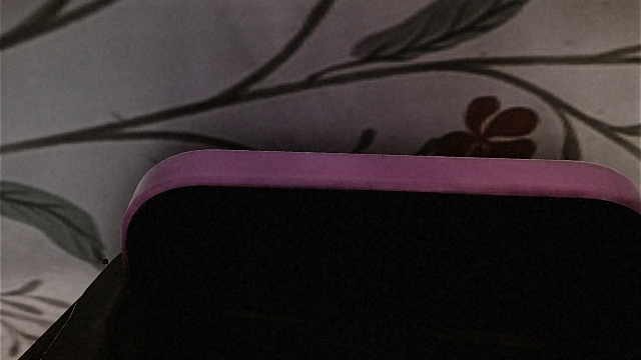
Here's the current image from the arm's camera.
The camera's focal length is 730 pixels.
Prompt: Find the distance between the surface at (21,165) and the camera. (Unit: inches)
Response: Roughly 4.5 in from the viewpoint.

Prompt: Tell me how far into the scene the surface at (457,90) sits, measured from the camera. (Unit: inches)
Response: About 4.3 in.

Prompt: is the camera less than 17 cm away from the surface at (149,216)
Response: yes

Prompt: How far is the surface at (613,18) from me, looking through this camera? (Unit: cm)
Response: The surface at (613,18) sits about 10.5 cm away.

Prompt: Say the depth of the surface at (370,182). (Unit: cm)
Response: Its depth is about 8.9 cm.

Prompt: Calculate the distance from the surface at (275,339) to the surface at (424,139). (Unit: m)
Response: It comes to 0.038 m.

